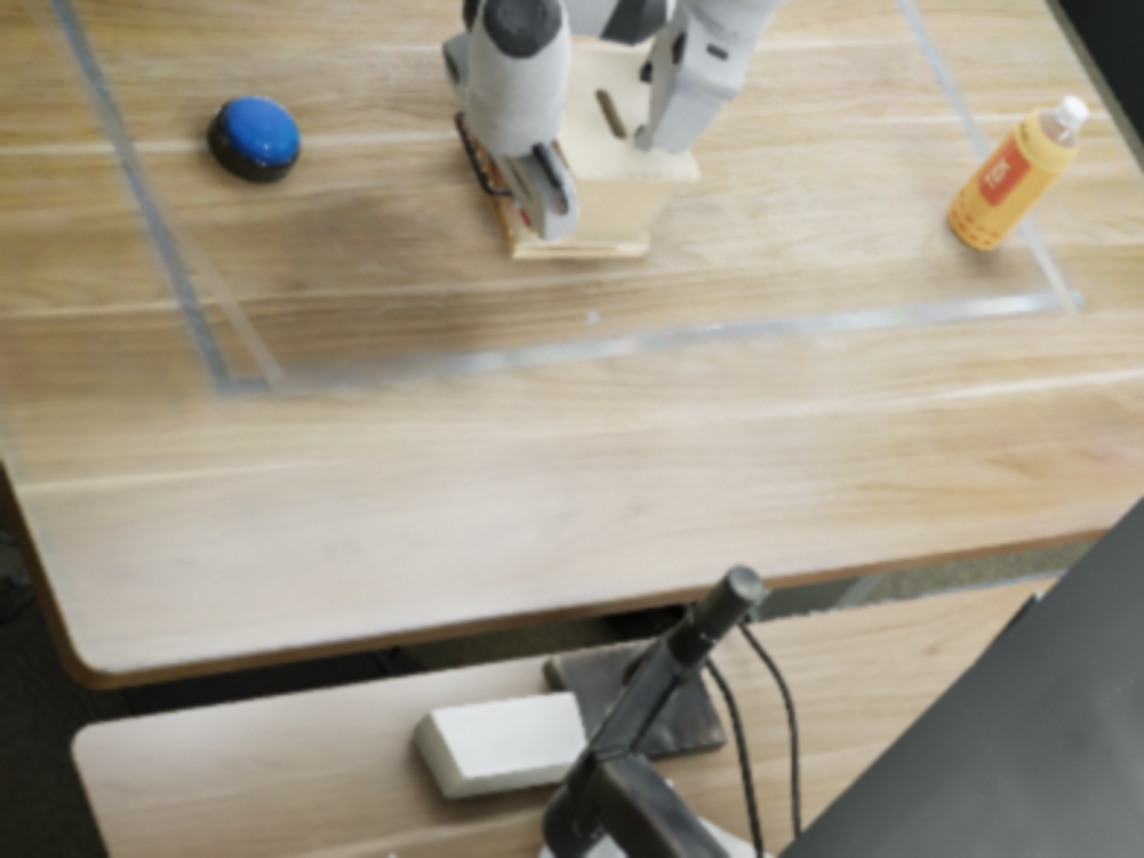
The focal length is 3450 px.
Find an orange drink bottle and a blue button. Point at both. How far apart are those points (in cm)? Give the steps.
Orange drink bottle: at (1008, 167), depth ≈ 353.7 cm
Blue button: at (240, 132), depth ≈ 312.6 cm
Gap in the image plane ≈ 72.9 cm
Depth gap = 353.7 - 312.6 = 41.1 cm
Distance = sqrt(gap in the image plane^2 + depth gap^2) = sqrt(72.9^2 + 41.1^2) = 83.7 cm
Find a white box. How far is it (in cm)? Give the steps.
Pixel: (519, 728)
Edges: (493, 701), (508, 791)
Span in pixels = sqrt((508 - 493)^2 + (791 - 701)^2) = 91 px
Physical span ≈ 7.5 cm
Distance = focal length * physical span / span in pixels = 3450 * 7.5 / 91 = 284.3 cm
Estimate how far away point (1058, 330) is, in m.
3.604
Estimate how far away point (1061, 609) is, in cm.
182.4
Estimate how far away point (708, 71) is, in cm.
313.9
